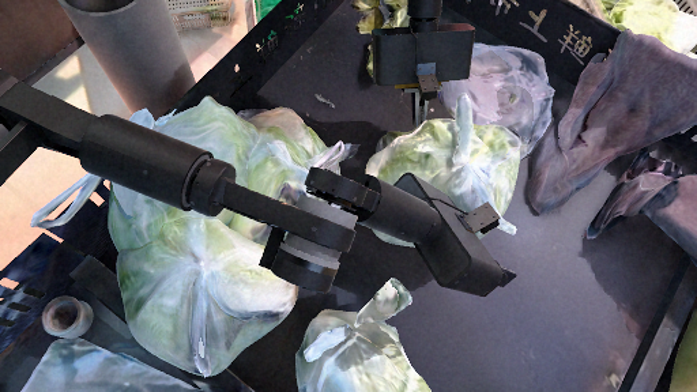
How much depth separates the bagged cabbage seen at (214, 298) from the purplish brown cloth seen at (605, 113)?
Depth difference is 23.9 centimetres.
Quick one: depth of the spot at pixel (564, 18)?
The depth is 83.4 centimetres.
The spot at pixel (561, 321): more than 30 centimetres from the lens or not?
Yes
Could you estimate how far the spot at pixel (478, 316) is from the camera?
Around 75.8 centimetres.
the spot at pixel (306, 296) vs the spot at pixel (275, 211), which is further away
The spot at pixel (306, 296) sits farther back.
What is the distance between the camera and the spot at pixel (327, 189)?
Estimated at 42.1 centimetres.
